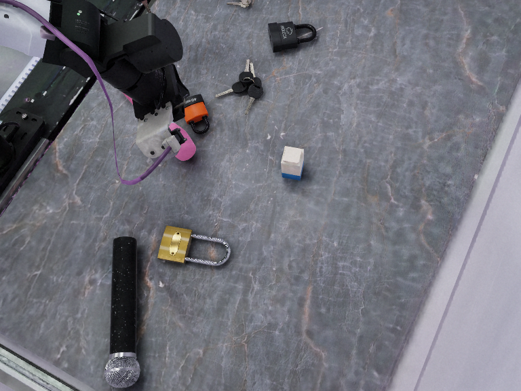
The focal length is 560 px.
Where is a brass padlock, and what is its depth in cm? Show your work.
Position in the image: (174, 251)
Endpoints: (160, 242), (229, 254)
Size in pixels = √((229 − 160)² + (254 − 242)²) = 70 px
True size ≈ 11.6 cm
Distance = focal length × true size / size in pixels = 560 × 11.6 / 70 = 92.8 cm
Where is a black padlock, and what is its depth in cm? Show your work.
Position in the image: (286, 36)
Endpoints: (269, 38), (316, 31)
Size in pixels = √((316 − 269)² + (38 − 31)²) = 48 px
True size ≈ 9.1 cm
Distance = focal length × true size / size in pixels = 560 × 9.1 / 48 = 106.2 cm
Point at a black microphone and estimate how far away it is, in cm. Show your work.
Position in the image: (125, 294)
Endpoints: (122, 236), (122, 387)
Size in pixels = 387 − 236 = 151 px
True size ≈ 23.1 cm
Distance = focal length × true size / size in pixels = 560 × 23.1 / 151 = 85.7 cm
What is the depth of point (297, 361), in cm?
84.9
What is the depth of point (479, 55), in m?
1.031
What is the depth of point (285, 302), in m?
0.884
